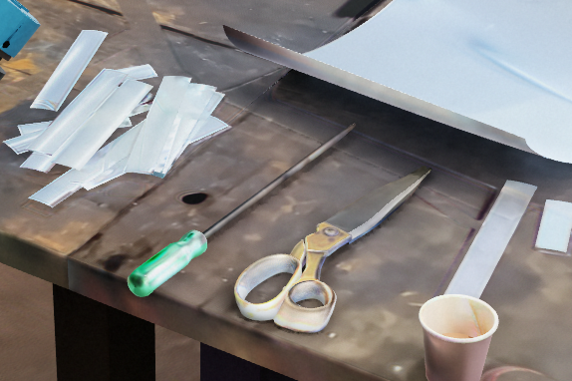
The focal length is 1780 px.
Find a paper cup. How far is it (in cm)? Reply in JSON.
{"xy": [466, 323], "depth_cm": 115.6}
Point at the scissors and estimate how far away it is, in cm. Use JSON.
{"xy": [298, 288], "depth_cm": 121.7}
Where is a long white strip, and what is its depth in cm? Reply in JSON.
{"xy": [511, 211], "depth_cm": 132.2}
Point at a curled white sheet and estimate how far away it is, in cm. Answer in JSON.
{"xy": [456, 64], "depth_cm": 151.2}
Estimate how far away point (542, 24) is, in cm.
153.2
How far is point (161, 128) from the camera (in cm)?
140.4
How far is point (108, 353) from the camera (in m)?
1.444
